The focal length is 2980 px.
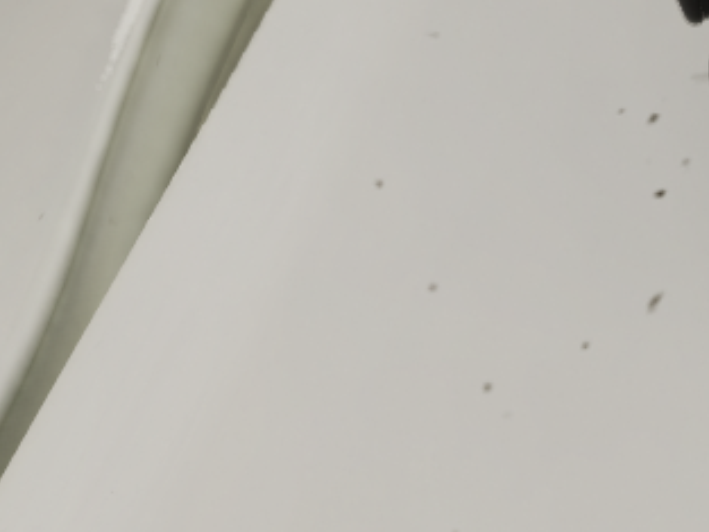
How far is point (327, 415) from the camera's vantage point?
1.292 feet

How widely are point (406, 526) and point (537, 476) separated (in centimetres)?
1.8

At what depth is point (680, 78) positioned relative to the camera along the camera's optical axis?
1.368 feet

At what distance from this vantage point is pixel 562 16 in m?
0.431

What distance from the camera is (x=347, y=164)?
42.3 centimetres

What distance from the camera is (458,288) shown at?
0.402 metres

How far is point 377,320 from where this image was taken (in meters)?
0.402

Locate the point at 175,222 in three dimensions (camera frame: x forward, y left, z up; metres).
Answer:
(0.432, 0.026, 0.006)

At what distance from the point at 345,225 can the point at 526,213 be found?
26mm

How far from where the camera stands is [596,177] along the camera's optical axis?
1.341 feet

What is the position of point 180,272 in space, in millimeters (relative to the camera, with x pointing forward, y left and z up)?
(422, 24, -1)

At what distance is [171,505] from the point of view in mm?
391

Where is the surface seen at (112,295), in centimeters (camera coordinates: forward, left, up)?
(42.8, 3.4, -0.4)

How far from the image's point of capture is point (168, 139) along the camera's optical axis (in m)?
0.482
